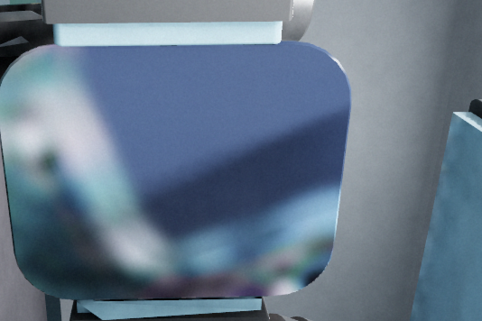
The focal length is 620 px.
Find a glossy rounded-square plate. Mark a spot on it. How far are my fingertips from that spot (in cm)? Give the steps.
Where the fingertips would meet: pixel (162, 228), depth ≈ 7.3 cm
Glossy rounded-square plate: pixel (79, 141), depth ≈ 8.2 cm
Ahead = object depth − fingertip depth = 8.2 − 7.3 = 0.9 cm
Right of the fingertips ≈ -1.1 cm
Down from the fingertips ≈ -1.1 cm
Distance = √(ahead² + right² + down²) = √(0.9² + (-1.1)² + (-1.1)²) = 1.8 cm
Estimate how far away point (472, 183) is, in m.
0.063
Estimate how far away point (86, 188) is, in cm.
8.5
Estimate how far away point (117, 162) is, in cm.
8.3
